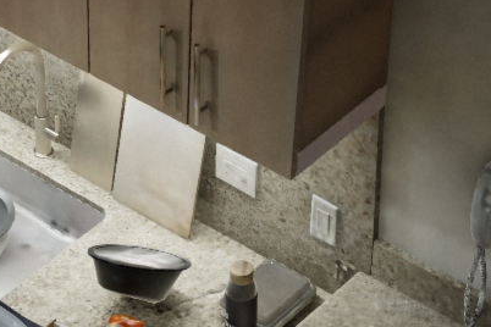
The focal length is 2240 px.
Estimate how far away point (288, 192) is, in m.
5.000
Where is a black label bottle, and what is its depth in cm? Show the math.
Location: (241, 310)
Edges: (224, 302), (257, 302)
Size in the image = 257 - 224 = 33 px
Real size ≈ 7.1 cm
Distance = focal length × real size / size in the image = 2240 × 7.1 / 33 = 481.9 cm
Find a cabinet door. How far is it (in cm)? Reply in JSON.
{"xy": [149, 14], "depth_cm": 451.6}
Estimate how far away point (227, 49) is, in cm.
441.0
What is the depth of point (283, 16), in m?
4.252
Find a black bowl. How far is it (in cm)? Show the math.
Location: (147, 264)
Edges: (93, 260), (175, 281)
Size in the image = √((175 - 93)² + (281 - 260)²) = 85 px
Real size ≈ 19.2 cm
Distance = focal length × real size / size in the image = 2240 × 19.2 / 85 = 506.0 cm
